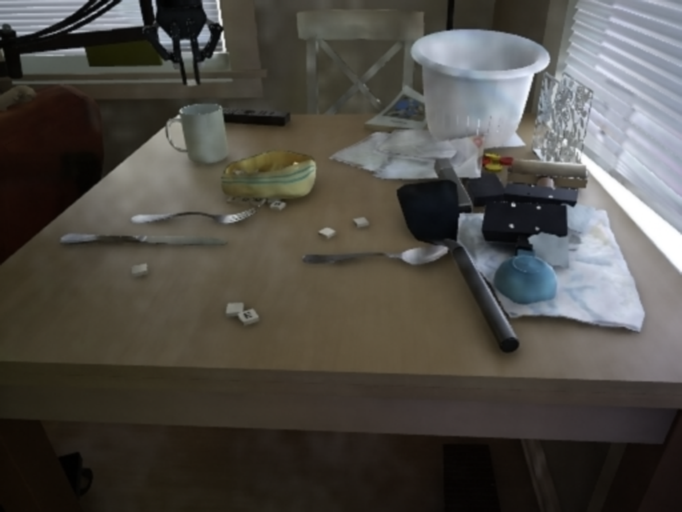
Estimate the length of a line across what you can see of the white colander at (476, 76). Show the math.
Physical size ≈ 22.1 cm
Endpoints: (466, 137), (484, 30)
Apparent size = √((484 - 466)² + (137 - 30)²) = 109 px
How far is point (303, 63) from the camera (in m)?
1.99
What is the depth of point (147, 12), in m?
0.93
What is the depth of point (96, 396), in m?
0.58
